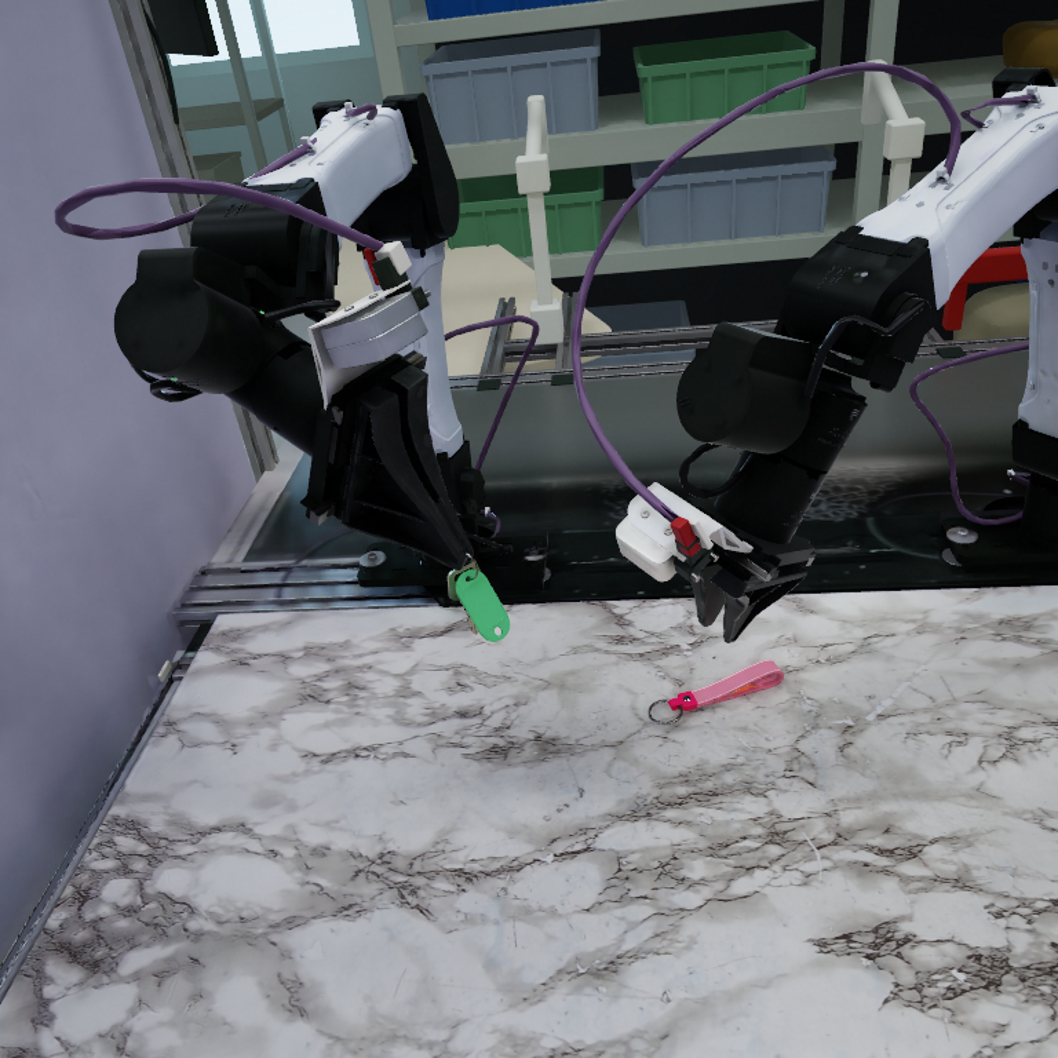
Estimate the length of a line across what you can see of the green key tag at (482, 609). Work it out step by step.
True size: about 5.2 cm
Opposite edges: (457, 570), (501, 639)
Apparent size = sqrt((501 - 457)^2 + (639 - 570)^2) = 82 px
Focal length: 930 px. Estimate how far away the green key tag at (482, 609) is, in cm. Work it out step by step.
Distance from the camera = focal length * true size / apparent size = 930 * 5.2 / 82 = 59.0 cm
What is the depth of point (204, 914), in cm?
68.6
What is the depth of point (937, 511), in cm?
101.6
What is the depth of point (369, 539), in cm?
109.0
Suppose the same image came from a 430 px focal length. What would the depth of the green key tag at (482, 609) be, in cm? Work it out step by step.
Distance from the camera = focal length * true size / apparent size = 430 * 5.2 / 82 = 27.3 cm
